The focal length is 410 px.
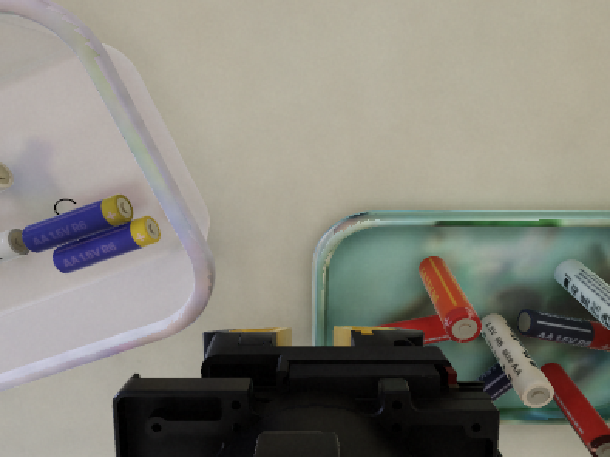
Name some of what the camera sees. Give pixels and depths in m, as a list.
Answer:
- battery (39, 236): 0.185 m

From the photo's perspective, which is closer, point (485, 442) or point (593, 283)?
point (485, 442)

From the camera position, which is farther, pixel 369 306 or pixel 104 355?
pixel 369 306

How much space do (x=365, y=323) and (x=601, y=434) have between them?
0.112 metres

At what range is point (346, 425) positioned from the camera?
9.8 cm

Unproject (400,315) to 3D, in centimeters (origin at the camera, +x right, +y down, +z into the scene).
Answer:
(4.9, 4.4, 21.3)

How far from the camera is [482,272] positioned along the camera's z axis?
201mm

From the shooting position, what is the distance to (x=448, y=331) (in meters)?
0.158

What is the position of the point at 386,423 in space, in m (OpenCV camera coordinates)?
(0.021, 0.049, 0.104)

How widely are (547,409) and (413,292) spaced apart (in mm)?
112

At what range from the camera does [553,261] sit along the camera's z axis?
198 millimetres

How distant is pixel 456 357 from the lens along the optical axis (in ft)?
0.730

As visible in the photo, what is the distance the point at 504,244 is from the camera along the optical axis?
195 millimetres

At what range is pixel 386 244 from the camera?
0.646ft

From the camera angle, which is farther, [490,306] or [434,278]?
[490,306]

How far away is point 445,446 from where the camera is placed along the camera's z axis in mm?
110

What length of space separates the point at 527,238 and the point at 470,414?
0.387 feet

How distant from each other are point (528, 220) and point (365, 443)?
0.135m
